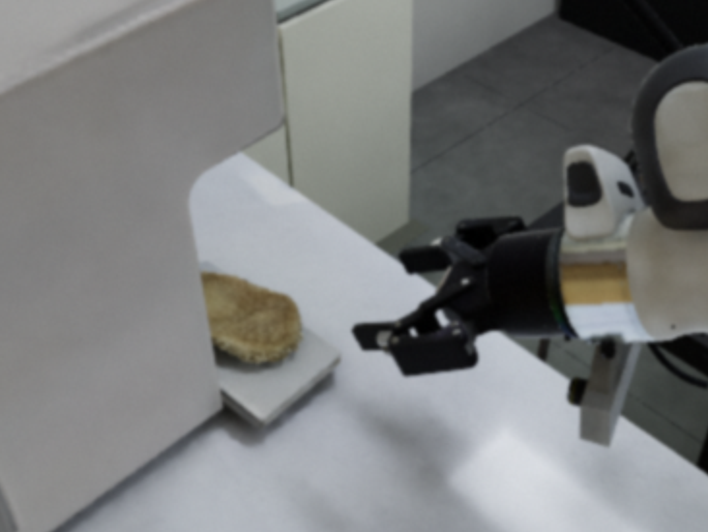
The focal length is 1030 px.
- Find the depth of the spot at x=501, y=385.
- About 882 mm
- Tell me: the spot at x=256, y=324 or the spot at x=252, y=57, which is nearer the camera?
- The spot at x=252, y=57
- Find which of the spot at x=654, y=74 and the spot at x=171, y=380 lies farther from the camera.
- The spot at x=171, y=380
